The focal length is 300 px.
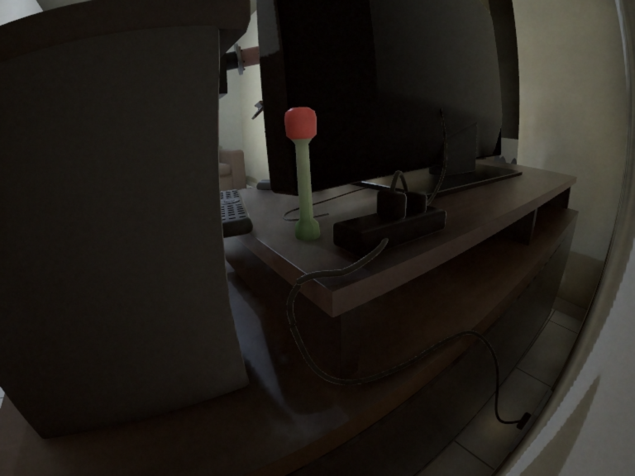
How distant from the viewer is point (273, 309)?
1.302 ft

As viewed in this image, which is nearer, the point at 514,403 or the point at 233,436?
the point at 233,436

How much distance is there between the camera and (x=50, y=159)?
13.6cm

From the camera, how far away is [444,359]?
313 millimetres

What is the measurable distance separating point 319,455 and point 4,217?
0.327 m

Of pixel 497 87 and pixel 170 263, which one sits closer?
pixel 170 263

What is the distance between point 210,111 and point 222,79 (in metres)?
1.185

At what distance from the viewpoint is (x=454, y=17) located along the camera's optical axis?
0.487 meters

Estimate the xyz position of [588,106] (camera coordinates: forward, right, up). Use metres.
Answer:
(0.823, 1.189, 0.579)

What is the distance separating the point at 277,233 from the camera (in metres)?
0.333

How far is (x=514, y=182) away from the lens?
0.628m

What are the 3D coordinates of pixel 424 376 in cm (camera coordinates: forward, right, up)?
(29.4, 12.0, -15.5)

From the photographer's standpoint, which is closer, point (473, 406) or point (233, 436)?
point (233, 436)

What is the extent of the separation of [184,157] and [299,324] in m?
0.223

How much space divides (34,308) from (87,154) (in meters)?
0.126

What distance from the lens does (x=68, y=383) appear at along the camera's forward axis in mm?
172

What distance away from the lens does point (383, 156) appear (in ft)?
1.494

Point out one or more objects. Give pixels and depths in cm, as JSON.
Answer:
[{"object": "black power strip", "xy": [395, 222], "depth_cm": 27.5}, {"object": "green rod", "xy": [303, 231], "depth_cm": 30.5}]
